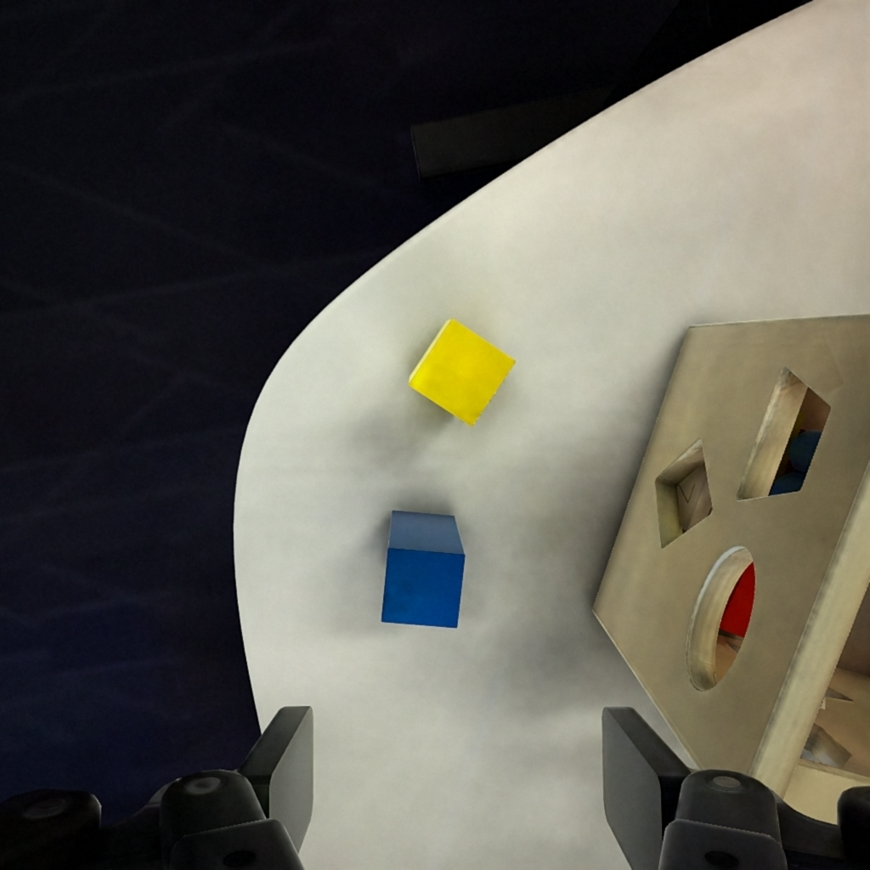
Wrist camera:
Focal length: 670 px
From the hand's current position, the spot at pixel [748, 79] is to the right.
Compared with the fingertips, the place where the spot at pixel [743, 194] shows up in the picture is higher.
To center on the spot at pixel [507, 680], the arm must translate right.
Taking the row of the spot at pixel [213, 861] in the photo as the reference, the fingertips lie above it.
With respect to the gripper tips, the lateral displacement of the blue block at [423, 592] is 9 mm to the left.
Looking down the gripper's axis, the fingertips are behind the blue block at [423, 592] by 110 mm.
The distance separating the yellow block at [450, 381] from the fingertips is 130 mm.
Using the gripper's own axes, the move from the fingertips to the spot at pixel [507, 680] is 30 mm to the right, 35 mm down and 184 mm forward.
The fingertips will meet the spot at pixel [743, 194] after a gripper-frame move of 131 mm to the right, 184 mm up and 137 mm forward.
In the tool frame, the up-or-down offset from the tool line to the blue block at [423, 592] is 16 mm up.
